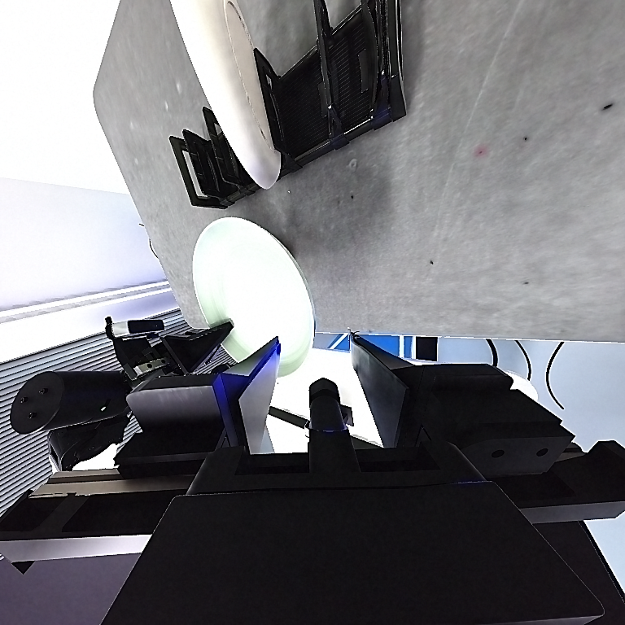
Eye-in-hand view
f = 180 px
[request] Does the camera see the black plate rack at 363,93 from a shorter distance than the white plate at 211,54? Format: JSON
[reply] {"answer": false}
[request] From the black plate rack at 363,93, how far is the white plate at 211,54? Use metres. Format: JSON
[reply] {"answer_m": 0.189}
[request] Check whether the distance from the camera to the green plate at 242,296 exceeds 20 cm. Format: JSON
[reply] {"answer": true}
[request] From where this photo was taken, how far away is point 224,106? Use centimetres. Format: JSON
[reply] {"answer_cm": 17.4}
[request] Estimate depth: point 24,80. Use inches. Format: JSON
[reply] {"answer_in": 19.0}
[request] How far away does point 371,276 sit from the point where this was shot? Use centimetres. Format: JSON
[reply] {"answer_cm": 32.8}
